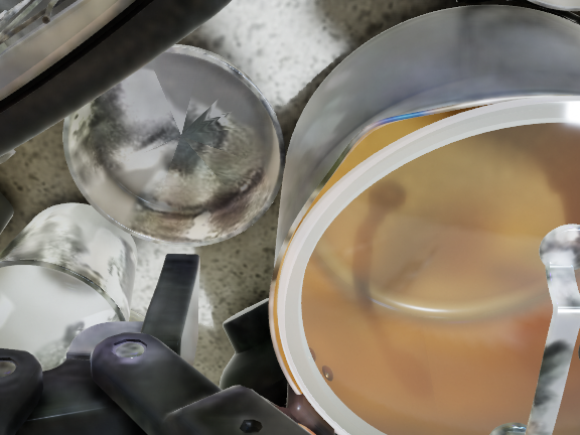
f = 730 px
Distance of the spot at 94,350 from the lens? Reply in plain English.
Answer: 11.2 centimetres from the camera.
How far away from the viewer does the spot at 260,129 sit? Reply in plain English.
Answer: Looks like 43.9 centimetres.
Give me the depth of the spot at 445,25. Reply in plain English.
Answer: About 36.4 centimetres.
Report the depth value at the spot at 340,93. Reply in plain English.
Answer: It's roughly 36.7 centimetres from the lens.
